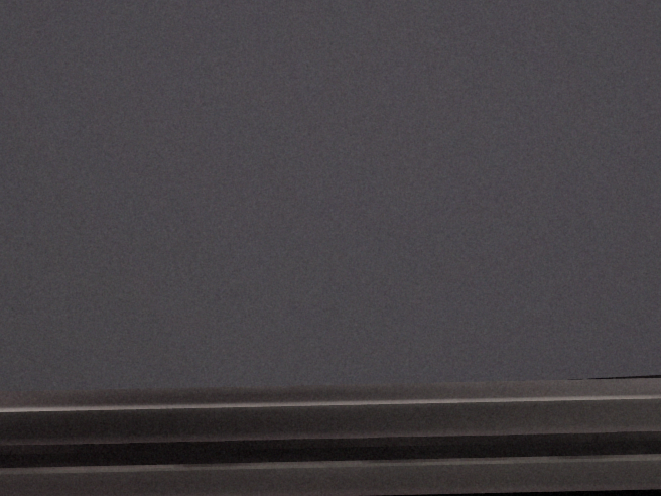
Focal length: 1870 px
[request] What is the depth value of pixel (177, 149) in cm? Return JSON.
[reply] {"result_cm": 48.3}
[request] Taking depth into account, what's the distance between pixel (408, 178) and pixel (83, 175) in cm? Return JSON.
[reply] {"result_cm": 8.4}
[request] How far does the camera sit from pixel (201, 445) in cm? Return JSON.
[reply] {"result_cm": 51.3}
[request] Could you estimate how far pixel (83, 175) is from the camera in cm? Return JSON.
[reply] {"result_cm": 48.6}
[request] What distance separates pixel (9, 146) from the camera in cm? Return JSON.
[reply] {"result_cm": 48.3}
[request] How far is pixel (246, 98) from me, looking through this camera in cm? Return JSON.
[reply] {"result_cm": 47.8}
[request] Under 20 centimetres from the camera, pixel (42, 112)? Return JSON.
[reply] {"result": false}
